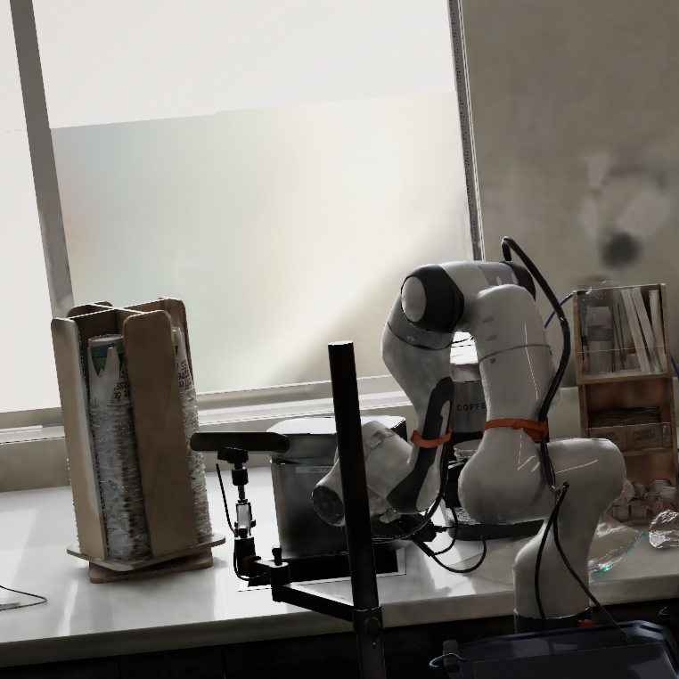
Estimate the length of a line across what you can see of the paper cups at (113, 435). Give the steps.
Real size ≈ 34.9 cm
Edge pixels: (105, 364), (129, 560)
Size in pixels = sqrt((129 - 105)^2 + (560 - 364)^2) = 197 px
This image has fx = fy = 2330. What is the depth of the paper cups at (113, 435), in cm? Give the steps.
Depth = focal length * real size / size in pixels = 2330 * 34.9 / 197 = 412.8 cm
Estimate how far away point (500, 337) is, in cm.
342.4
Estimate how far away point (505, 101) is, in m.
4.70
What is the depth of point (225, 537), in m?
4.30
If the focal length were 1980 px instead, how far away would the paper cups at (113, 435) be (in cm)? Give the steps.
Depth = focal length * real size / size in pixels = 1980 * 34.9 / 197 = 350.8 cm
